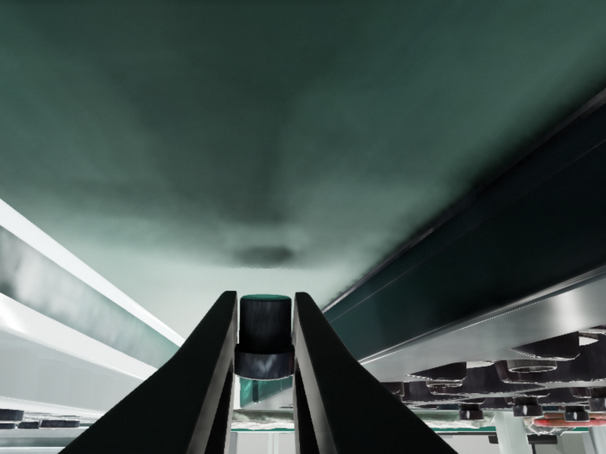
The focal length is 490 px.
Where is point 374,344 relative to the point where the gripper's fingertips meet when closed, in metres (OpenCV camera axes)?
(0.027, 0.010, 0.007)

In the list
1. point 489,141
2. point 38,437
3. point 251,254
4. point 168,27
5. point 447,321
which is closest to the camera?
point 168,27

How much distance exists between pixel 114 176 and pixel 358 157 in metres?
0.04

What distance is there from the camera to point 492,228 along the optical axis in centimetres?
8.2

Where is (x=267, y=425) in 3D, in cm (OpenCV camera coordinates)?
(-5.8, 32.5, 79.7)

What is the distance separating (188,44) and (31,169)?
0.04 m

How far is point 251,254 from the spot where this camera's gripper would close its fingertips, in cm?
1.4

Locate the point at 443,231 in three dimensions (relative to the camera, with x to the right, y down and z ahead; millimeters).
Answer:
(27, 1, 95)

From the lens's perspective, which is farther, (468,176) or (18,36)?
(468,176)

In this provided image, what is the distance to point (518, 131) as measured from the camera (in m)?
0.07

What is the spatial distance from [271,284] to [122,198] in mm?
59

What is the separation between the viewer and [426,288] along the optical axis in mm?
101

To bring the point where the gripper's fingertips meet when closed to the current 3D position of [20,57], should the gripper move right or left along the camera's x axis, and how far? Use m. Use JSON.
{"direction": "left", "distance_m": 0.023}

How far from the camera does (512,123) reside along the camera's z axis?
0.224 feet

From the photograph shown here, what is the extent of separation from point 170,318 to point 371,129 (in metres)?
0.13

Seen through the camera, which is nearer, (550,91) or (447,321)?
(550,91)

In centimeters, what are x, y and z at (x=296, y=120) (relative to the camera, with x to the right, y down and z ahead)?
(-0.1, -1.5, 6.7)

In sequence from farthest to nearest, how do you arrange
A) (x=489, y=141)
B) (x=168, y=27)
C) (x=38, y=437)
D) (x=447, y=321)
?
(x=38, y=437) → (x=447, y=321) → (x=489, y=141) → (x=168, y=27)

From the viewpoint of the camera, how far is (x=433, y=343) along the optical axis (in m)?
0.10

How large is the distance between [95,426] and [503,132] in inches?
2.65

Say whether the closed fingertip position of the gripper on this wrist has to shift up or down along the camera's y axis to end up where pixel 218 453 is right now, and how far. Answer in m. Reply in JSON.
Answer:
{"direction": "down", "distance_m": 0.024}

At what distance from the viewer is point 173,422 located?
6.1 cm

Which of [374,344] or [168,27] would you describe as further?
[374,344]

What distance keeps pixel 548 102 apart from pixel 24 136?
0.236 feet

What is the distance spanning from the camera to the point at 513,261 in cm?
7.7

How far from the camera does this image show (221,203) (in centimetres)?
9.0

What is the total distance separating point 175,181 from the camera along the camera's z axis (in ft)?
0.27
